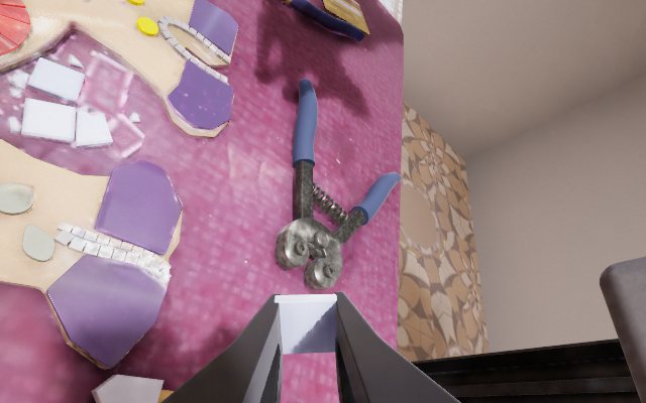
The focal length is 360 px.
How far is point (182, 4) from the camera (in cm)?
26.7
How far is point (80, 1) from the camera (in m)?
0.21
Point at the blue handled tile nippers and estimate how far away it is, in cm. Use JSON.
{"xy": [296, 233], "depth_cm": 24.2}
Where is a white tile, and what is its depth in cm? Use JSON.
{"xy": [301, 322], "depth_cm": 10.7}
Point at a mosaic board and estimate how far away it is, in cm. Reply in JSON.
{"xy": [57, 252], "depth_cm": 15.7}
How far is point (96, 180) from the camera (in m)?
0.18
